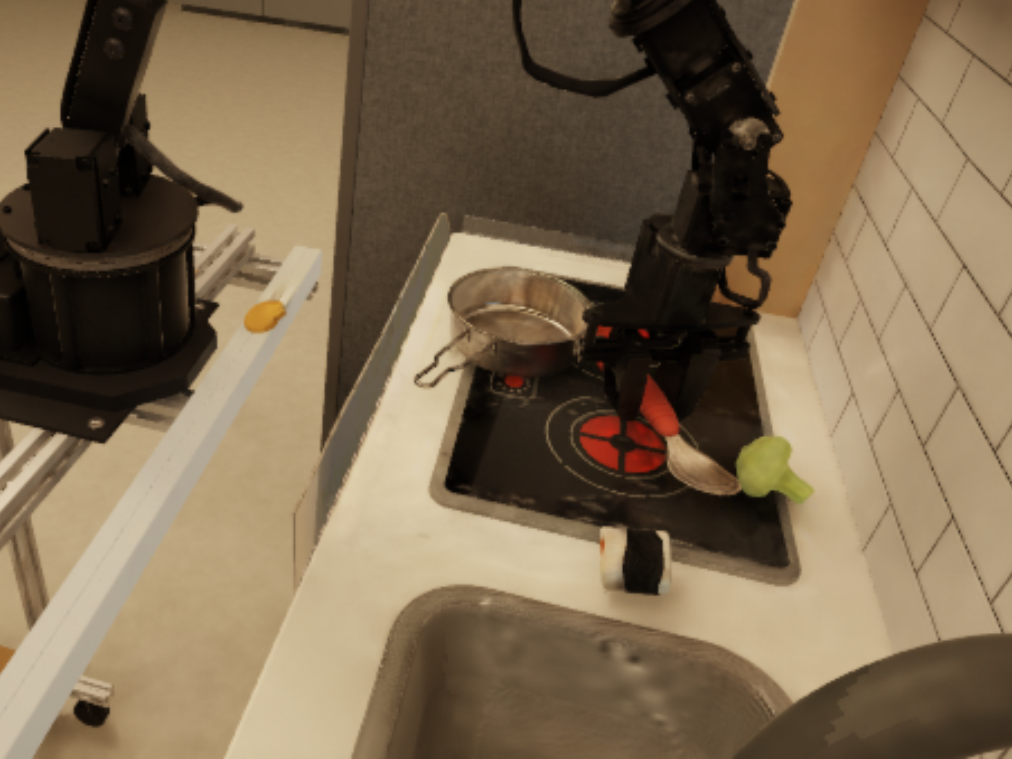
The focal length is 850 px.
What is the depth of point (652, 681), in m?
0.397
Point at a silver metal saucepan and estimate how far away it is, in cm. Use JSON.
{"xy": [516, 323], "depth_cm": 60.4}
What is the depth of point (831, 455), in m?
0.518
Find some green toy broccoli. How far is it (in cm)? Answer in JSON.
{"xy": [760, 475], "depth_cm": 46.0}
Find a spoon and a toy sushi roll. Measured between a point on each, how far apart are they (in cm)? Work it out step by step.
Spoon: pixel (710, 475), depth ~ 45.3 cm
Toy sushi roll: pixel (650, 556), depth ~ 39.1 cm
Difference across the image ~ 5.9 cm
Depth difference = 45.3 - 39.1 = 6.2 cm
Distance = sqrt(difference across the image**2 + depth difference**2) = sqrt(5.9**2 + 6.2**2) = 8.6 cm
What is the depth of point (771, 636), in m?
0.402
